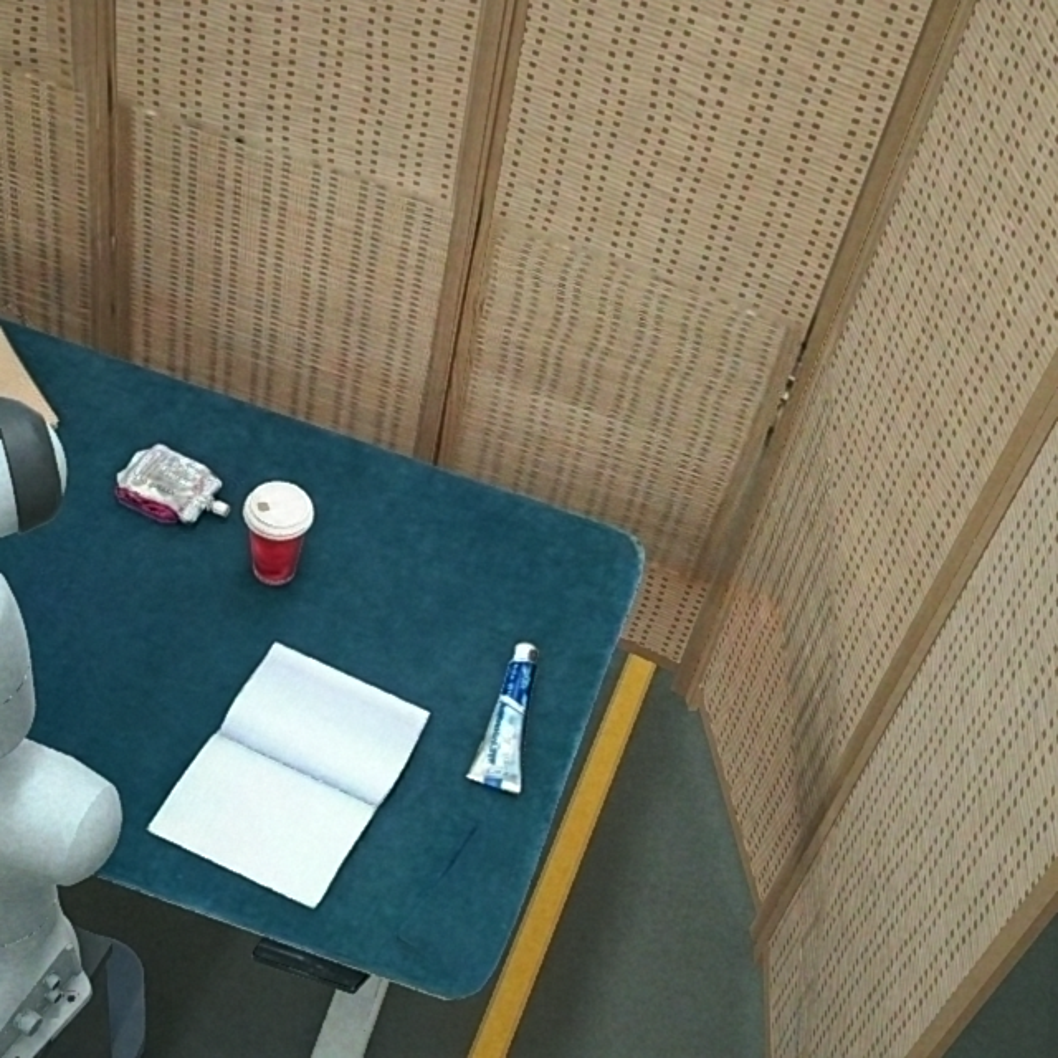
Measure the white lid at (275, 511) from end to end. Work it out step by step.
Physical size ≈ 8.1 cm
Endpoints: (243, 511), (312, 511)
Size in the image = 312 - 243 = 69 px
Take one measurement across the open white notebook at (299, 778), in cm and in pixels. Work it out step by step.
Physical size ≈ 20.9 cm
Endpoints: (219, 727), (368, 822)
Size in the image = √((368 - 219)² + (822 - 727)²) = 177 px
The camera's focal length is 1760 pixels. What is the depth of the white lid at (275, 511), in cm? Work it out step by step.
Depth = focal length · physical size / size in the image = 1760 · 8.1 / 69 = 206.6 cm
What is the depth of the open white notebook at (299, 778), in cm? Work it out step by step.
Depth = focal length · physical size / size in the image = 1760 · 20.9 / 177 = 207.8 cm
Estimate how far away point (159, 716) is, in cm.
202.5
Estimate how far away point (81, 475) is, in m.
2.235
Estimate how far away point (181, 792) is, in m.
1.952
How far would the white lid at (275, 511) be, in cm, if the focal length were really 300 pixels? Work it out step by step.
Depth = focal length · physical size / size in the image = 300 · 8.1 / 69 = 35.2 cm
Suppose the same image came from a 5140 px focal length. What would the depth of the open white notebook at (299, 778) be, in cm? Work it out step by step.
Depth = focal length · physical size / size in the image = 5140 · 20.9 / 177 = 606.9 cm
